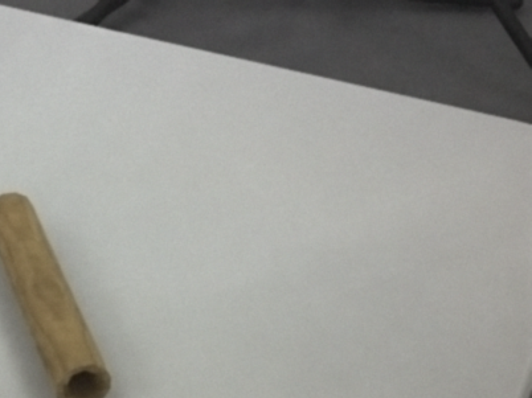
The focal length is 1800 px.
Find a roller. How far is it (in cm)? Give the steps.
Location: (20, 229)
Edge pixels: (21, 311), (71, 289)
Size in pixels = √((71 - 21)² + (311 - 289)²) = 55 px
True size ≈ 1.8 cm
Distance from the camera = focal length × true size / size in pixels = 1800 × 1.8 / 55 = 58.9 cm
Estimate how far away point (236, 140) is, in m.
0.71
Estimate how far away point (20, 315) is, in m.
0.61
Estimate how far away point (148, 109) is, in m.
0.72
